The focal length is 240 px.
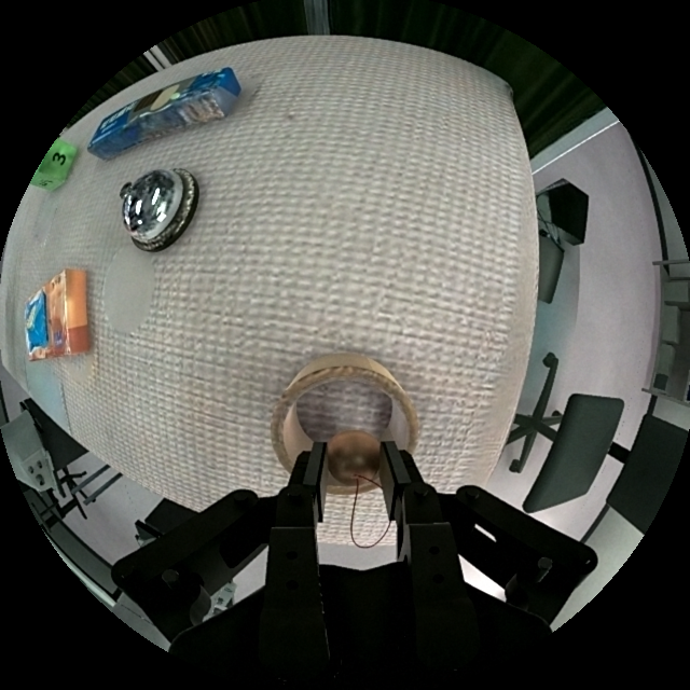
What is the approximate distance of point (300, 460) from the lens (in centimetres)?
10.2

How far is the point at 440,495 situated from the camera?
75mm

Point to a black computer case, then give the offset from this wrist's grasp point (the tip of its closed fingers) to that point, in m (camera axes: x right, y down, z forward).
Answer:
(568, 216), offset (1.128, -0.711, 0.629)

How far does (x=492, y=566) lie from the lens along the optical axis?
0.150ft

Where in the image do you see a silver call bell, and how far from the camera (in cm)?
(168, 196), 13.3 cm

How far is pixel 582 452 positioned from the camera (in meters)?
0.484

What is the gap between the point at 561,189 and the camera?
72.0 centimetres

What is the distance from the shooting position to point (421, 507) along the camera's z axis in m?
0.064

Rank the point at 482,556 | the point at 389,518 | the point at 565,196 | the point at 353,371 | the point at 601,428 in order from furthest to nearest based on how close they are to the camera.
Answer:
the point at 565,196 → the point at 601,428 → the point at 353,371 → the point at 389,518 → the point at 482,556

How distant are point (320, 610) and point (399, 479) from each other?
0.061 metres

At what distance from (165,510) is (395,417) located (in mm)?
401

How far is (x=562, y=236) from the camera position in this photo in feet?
2.668

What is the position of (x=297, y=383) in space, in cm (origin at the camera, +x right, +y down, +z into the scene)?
(-2.7, 2.2, 13.5)

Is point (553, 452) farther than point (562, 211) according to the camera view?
No

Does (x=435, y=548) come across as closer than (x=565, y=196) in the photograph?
Yes

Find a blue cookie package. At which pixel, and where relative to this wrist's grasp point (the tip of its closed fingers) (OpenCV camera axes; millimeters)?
(224, 96), offset (-120, -298, 15)

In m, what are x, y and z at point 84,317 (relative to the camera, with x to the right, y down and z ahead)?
(-0.305, -0.032, 0.168)

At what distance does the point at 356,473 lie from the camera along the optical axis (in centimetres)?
10.7

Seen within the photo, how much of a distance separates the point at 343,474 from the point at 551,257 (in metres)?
1.348

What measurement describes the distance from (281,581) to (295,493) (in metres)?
0.037
